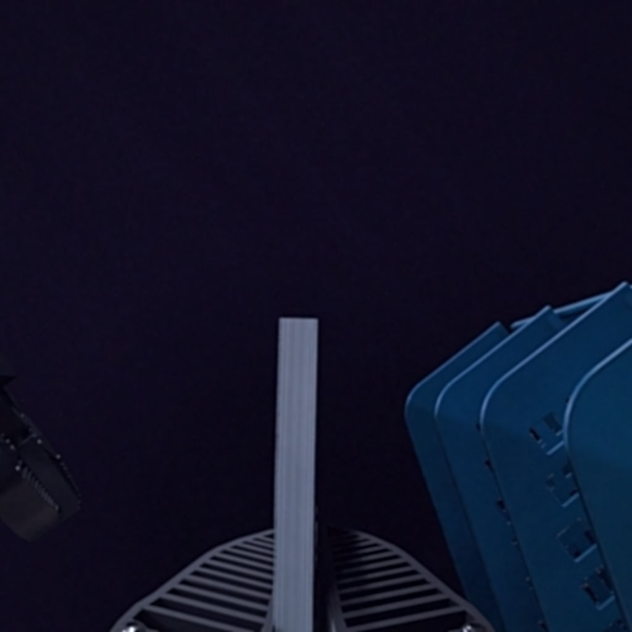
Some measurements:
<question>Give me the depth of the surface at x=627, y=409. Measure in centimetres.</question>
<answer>20.4</answer>
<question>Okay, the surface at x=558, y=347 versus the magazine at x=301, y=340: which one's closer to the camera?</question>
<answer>magazine at x=301, y=340</answer>
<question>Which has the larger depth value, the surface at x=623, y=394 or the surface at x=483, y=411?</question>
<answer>surface at x=483, y=411</answer>
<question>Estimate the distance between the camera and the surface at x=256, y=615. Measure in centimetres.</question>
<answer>11.8</answer>
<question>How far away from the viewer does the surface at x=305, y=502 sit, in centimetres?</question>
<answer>11.4</answer>
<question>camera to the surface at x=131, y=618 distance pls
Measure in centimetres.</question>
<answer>11.4</answer>
